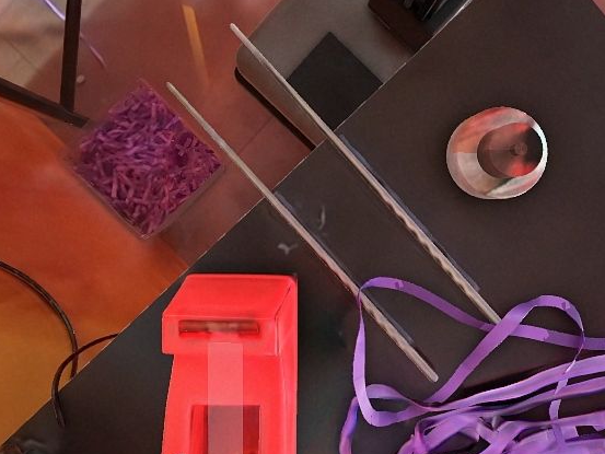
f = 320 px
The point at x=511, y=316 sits 7.3 in from the camera.
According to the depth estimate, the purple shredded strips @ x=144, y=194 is 30.4 in from the camera.
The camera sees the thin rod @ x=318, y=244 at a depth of 7.2 in.
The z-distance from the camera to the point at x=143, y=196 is 30.3 in.
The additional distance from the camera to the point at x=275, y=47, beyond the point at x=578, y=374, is 21.0 in.
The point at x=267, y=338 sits 4.8 in from the camera.
